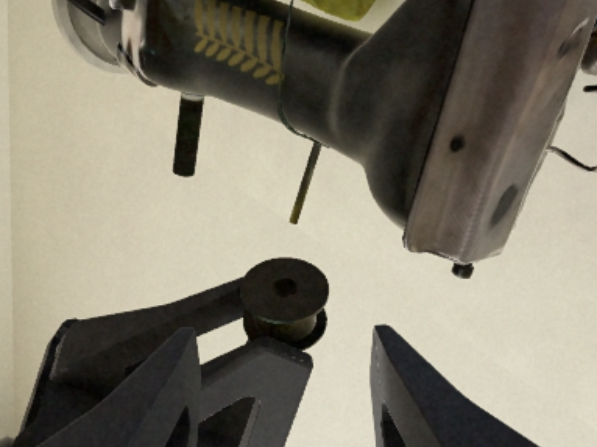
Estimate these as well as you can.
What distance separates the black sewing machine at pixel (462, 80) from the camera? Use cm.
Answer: 21.2 centimetres
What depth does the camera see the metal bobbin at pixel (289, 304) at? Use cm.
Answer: 13.4 centimetres
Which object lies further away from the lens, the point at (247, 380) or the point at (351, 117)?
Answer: the point at (351, 117)
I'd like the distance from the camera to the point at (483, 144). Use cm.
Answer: 22.2 centimetres
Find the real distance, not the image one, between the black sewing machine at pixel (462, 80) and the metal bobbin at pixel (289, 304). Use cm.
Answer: 11.8 centimetres
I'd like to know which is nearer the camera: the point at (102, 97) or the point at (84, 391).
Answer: the point at (84, 391)
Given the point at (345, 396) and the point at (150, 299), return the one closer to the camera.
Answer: the point at (345, 396)
